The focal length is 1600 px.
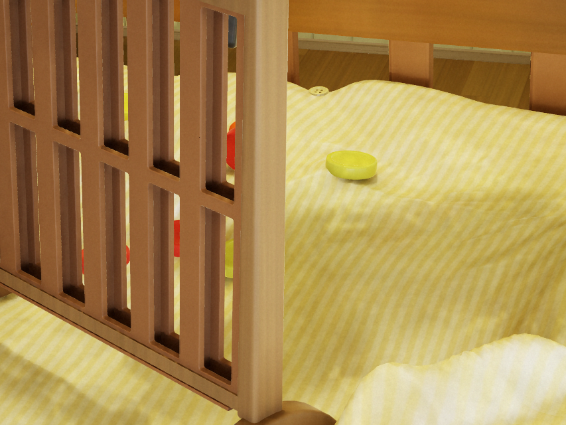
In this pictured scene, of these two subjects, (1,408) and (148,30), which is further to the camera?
(1,408)

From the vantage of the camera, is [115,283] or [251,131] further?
[115,283]

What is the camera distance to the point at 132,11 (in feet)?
2.314

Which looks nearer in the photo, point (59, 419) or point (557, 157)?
point (59, 419)

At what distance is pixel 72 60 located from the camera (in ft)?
2.522

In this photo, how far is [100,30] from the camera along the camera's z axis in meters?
0.729

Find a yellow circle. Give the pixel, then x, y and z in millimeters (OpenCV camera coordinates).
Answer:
(366, 169), at (51, -27, 984)

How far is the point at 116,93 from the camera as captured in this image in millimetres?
750

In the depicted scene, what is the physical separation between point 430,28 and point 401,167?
0.440 feet

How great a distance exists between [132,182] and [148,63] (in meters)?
0.061

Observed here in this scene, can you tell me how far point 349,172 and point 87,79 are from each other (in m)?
0.277

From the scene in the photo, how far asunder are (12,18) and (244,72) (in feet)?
0.572

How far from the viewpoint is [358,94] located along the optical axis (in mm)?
1107

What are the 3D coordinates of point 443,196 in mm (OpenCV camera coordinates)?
(98, -10, 976)

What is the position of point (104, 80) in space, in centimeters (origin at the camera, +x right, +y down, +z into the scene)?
(-8.3, -6.2, 74.8)

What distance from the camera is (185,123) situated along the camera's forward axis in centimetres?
70.1

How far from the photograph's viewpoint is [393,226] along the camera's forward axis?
95.2 centimetres

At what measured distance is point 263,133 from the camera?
0.671 m
